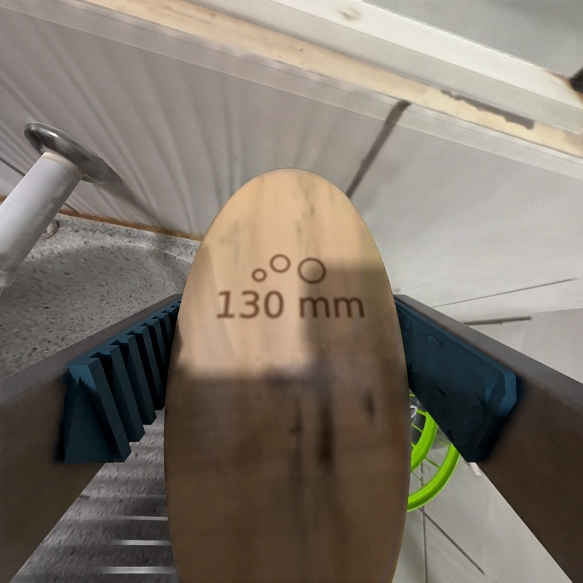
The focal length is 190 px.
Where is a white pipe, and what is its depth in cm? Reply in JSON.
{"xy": [23, 222], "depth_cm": 14.1}
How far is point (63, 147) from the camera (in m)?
0.152
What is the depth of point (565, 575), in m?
0.314
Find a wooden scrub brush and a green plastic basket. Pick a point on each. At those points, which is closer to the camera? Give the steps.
Wooden scrub brush: pixel (300, 274), depth ≈ 6.3 cm
Green plastic basket: pixel (427, 432), depth ≈ 53.1 cm
Compare the depths: 6.3 < 53.1
Closer: wooden scrub brush
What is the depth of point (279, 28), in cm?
9.7
